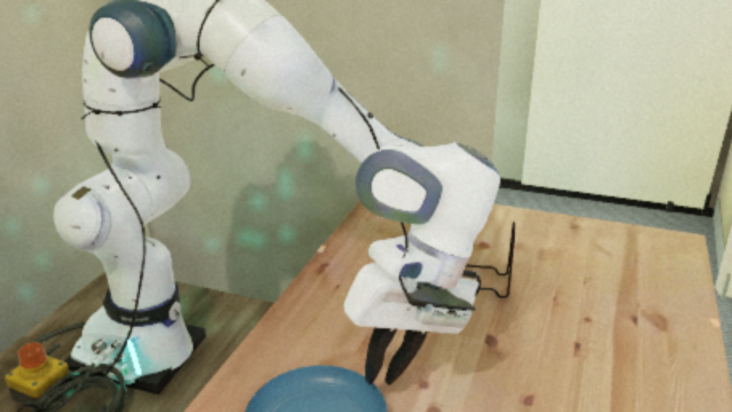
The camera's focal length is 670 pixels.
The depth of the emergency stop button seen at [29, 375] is 1.17 metres.
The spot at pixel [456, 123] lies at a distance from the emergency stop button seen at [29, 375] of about 0.98 metres.
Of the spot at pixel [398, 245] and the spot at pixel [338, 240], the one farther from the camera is the spot at pixel [338, 240].
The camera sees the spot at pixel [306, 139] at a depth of 1.63 metres.
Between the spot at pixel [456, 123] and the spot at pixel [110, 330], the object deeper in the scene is the spot at pixel [456, 123].
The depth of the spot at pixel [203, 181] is 1.78 metres.
